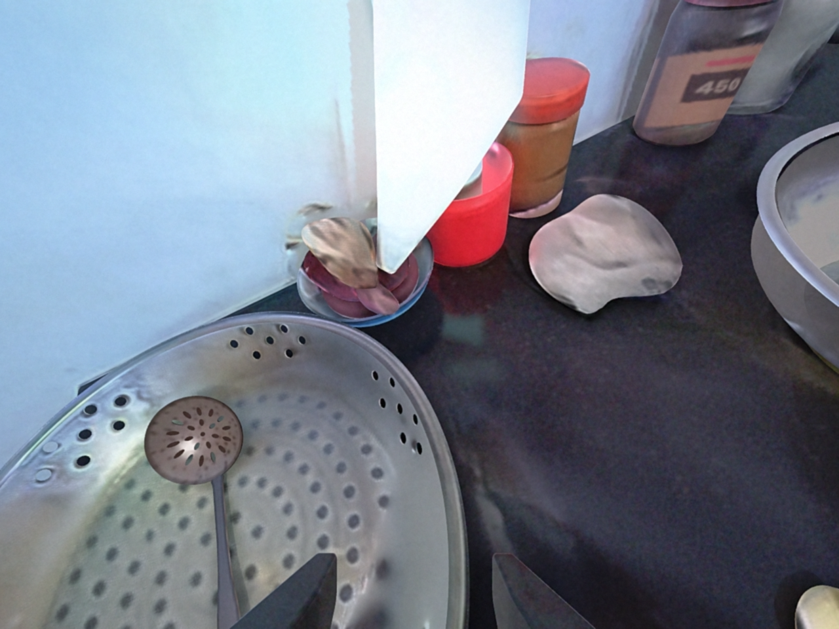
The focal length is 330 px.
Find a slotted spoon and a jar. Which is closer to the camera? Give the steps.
Slotted spoon: pixel (193, 408), depth: about 23.8 cm
Jar: pixel (683, 67), depth: about 31.8 cm
Compare the depths: 23.8 < 31.8
Closer: slotted spoon
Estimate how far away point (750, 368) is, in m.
0.225
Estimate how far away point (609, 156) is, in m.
0.380
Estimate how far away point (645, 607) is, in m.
0.167
